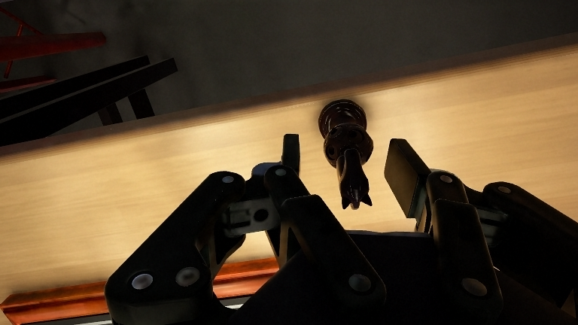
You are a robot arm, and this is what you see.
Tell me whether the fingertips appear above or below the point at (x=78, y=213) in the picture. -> The fingertips appear above the point at (x=78, y=213) in the picture.
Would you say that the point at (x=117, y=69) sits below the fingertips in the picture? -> No.
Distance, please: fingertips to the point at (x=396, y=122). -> It's 6.4 cm.
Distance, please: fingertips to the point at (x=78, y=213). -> It's 21.2 cm.
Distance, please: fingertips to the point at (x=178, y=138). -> It's 11.7 cm.
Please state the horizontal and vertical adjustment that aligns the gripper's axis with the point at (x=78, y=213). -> To center the point at (x=78, y=213) on the tool axis, the gripper moves 18.7 cm to the left and 8.1 cm down.
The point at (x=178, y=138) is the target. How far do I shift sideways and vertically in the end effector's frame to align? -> It's 10.0 cm to the left and 1.8 cm down in the gripper's frame.
